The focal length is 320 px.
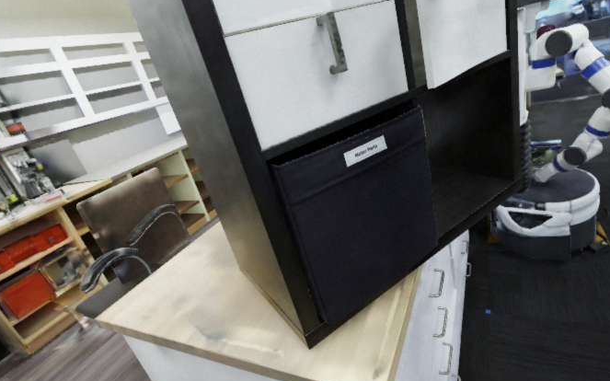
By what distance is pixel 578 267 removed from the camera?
167.4 cm

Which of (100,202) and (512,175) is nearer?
(512,175)

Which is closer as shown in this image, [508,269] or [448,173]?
[448,173]

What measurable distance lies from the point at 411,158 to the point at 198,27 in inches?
16.87

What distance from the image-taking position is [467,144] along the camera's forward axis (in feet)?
3.157

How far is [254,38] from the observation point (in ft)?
1.498

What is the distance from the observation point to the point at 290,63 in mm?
491

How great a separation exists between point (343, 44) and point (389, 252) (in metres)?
0.398

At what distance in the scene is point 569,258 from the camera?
169.2 centimetres

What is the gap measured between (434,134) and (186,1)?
0.872m

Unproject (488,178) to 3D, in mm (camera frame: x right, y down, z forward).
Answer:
(548, -34, 943)

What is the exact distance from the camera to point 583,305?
4.809 feet

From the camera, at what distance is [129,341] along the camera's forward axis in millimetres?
974

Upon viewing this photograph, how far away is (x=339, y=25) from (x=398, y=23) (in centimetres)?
13.9

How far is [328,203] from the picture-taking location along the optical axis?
542mm

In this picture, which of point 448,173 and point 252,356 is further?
point 448,173

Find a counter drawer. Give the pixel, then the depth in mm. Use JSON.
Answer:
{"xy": [454, 316], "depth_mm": 1158}

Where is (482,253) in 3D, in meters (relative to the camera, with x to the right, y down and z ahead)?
(1.112, 0.394, 1.980)
